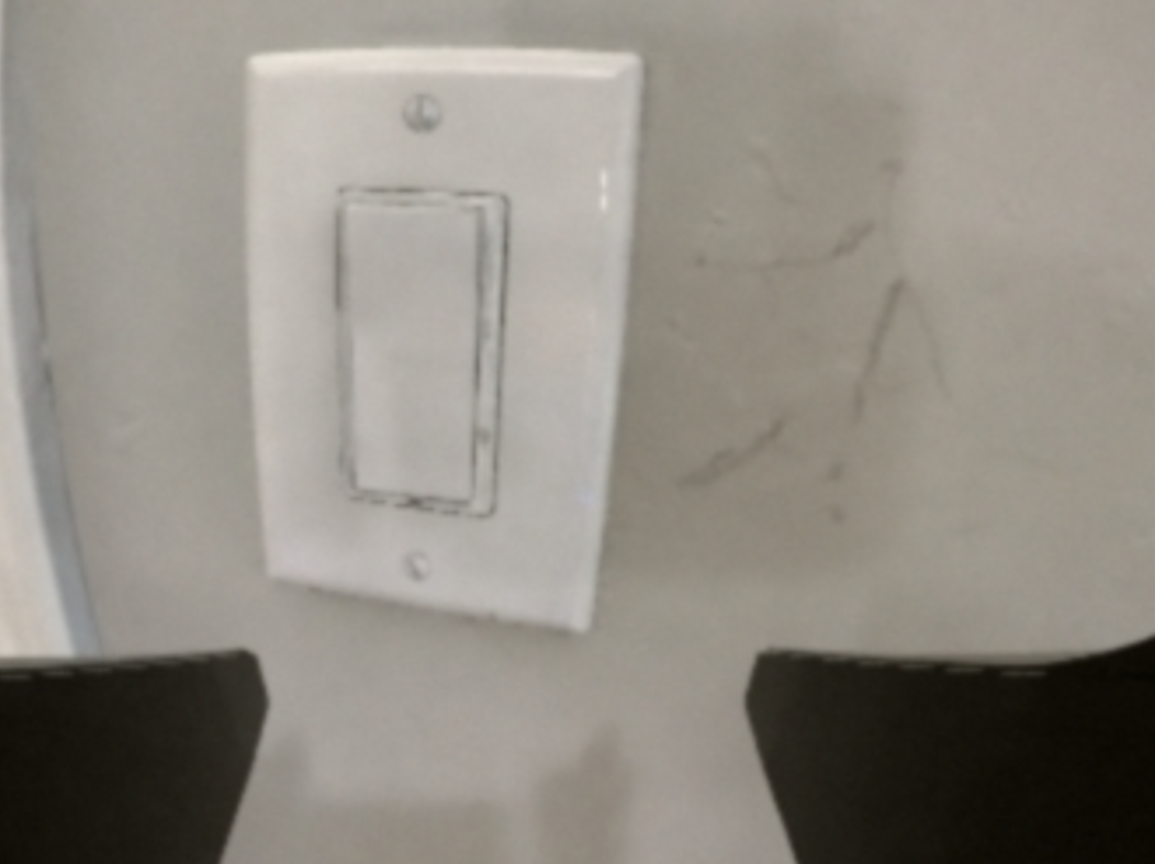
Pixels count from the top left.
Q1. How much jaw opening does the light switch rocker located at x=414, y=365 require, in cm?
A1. 2.6 cm

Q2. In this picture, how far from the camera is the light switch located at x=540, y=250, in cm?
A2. 14.5 cm

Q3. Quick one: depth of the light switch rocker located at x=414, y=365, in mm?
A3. 157 mm

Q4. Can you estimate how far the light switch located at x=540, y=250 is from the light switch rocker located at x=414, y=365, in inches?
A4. 1.3 in

